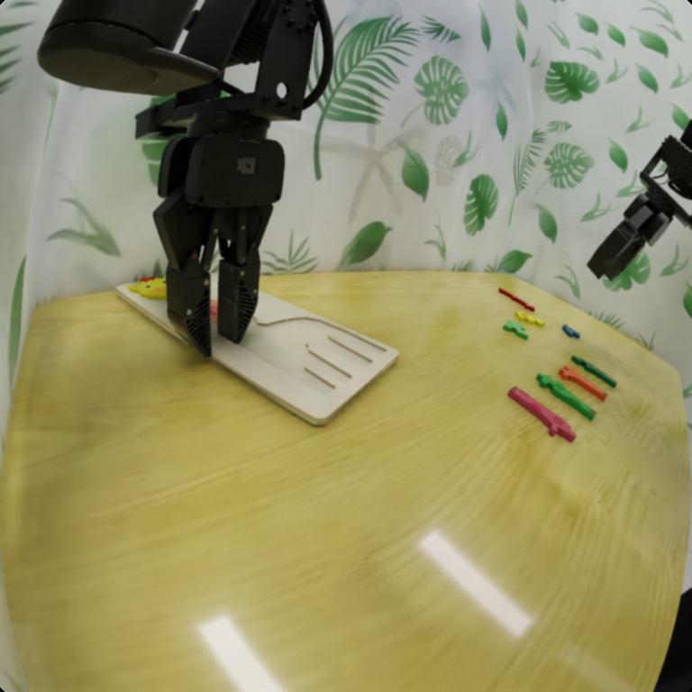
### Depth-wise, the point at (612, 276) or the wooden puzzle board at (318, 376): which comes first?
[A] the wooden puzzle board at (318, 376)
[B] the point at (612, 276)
[A]

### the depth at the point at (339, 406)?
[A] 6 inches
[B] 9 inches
[B]

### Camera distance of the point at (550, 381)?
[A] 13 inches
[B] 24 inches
[A]

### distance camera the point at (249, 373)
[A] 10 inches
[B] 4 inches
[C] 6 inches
[A]

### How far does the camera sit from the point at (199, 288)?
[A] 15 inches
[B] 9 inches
[B]

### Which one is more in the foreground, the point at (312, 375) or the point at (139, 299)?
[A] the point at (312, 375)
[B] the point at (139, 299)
[A]

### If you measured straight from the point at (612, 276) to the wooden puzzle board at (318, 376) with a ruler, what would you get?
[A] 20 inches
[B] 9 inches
[A]

